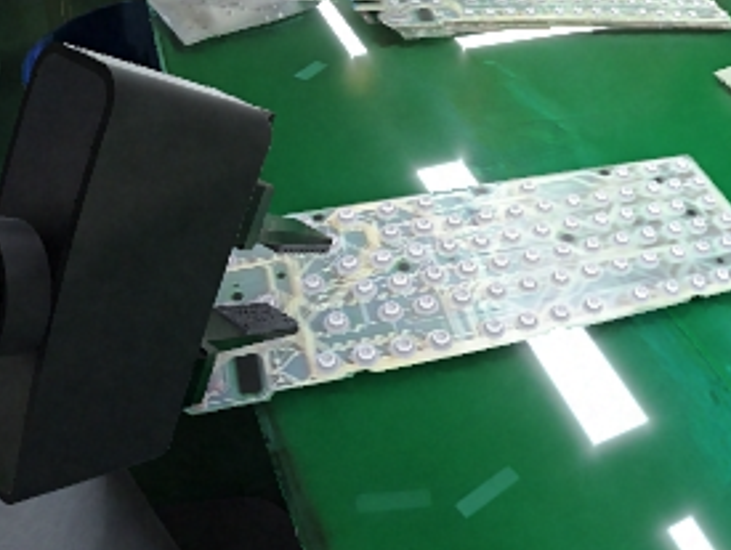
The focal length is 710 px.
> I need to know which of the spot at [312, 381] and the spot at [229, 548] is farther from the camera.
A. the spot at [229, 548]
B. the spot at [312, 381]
A
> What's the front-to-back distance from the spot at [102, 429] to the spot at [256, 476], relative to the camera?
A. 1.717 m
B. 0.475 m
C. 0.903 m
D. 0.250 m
C
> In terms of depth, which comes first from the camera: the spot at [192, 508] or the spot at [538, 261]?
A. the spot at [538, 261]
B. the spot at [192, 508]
A
